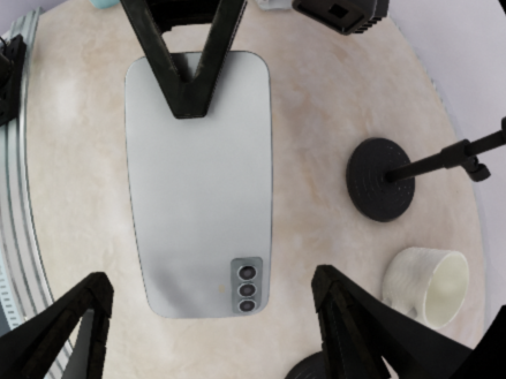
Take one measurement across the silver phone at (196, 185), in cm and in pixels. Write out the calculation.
Actual size ≈ 7.1 cm
Opposite edges: (129, 188), (272, 182)
Apparent size = √((272 − 129)² + (188 − 182)²) = 143 px
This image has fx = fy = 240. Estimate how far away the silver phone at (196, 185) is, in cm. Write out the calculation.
Depth = focal length × actual size / apparent size = 240 × 7.1 / 143 = 11.9 cm
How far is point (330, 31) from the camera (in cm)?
33.0
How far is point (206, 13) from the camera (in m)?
0.117
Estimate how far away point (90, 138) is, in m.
0.291
